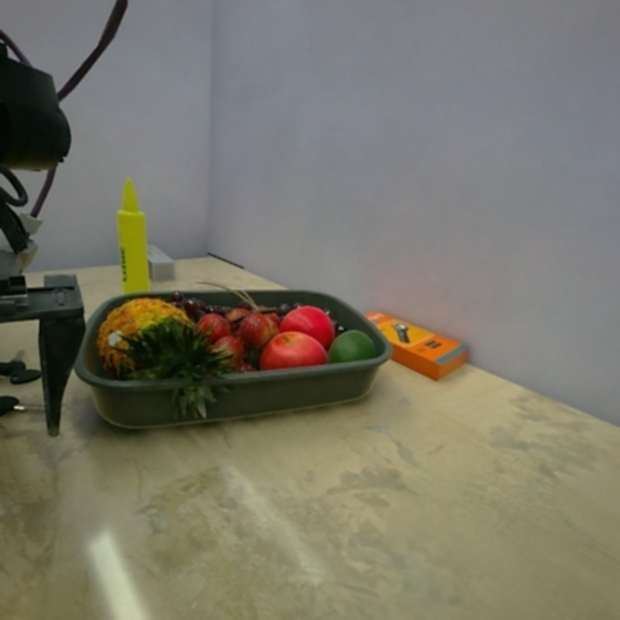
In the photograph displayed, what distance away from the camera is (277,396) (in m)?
0.39

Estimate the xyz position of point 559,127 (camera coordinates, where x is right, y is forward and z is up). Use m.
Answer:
(0.302, 0.441, 0.221)

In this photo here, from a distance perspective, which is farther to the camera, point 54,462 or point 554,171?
point 554,171

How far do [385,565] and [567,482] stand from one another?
0.22 meters

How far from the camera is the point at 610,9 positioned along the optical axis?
392 mm

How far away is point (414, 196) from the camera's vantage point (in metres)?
0.59

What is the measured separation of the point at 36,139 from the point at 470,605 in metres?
0.42

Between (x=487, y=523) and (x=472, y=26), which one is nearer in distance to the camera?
(x=487, y=523)

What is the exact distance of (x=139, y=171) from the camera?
2.930ft

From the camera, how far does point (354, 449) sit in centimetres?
36.5

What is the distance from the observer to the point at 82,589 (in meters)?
0.23

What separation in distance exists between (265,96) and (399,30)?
33.8 centimetres

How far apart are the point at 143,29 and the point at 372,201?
66.2cm

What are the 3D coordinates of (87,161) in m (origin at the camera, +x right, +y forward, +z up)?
(-0.496, 0.814, 0.332)

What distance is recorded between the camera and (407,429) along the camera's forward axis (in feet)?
1.32

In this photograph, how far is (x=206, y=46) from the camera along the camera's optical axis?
90.8cm

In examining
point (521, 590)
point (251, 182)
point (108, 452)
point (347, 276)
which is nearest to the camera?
point (521, 590)
